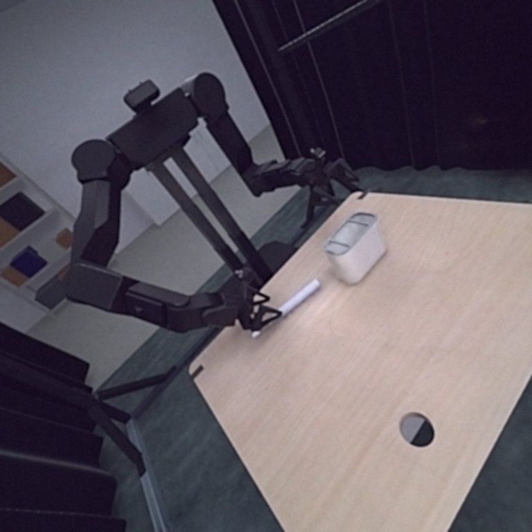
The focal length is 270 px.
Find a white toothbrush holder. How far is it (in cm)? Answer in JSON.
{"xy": [341, 249], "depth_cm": 71.2}
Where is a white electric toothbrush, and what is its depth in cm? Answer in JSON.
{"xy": [293, 301], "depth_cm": 71.4}
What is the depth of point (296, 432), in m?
0.51
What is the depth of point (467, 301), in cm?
52.2
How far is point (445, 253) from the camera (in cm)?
61.6
